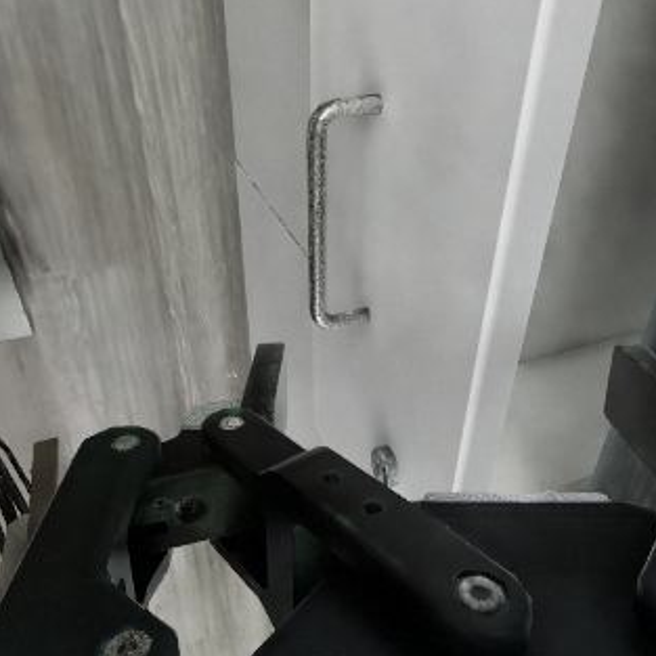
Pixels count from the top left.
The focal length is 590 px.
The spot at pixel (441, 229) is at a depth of 205 millimeters.
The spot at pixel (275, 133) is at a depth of 653 millimeters.
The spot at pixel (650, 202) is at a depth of 391 millimeters.
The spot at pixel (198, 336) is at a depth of 1151 millimeters.
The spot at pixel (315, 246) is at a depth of 251 millimeters.
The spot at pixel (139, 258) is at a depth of 1016 millimeters.
